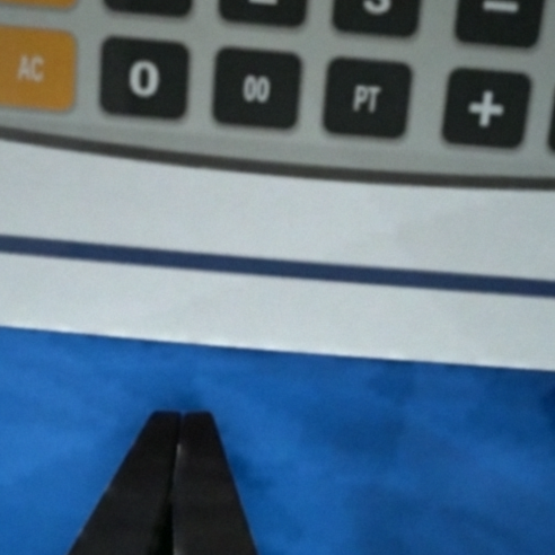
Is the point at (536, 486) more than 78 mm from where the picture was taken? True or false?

true

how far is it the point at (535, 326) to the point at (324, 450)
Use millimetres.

Roughly 58 mm.

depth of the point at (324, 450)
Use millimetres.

Approximately 146 mm.

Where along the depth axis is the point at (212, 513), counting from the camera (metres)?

Depth: 0.096 m.

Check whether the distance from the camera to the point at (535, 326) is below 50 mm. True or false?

false

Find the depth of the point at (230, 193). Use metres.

About 0.095 m from the camera.

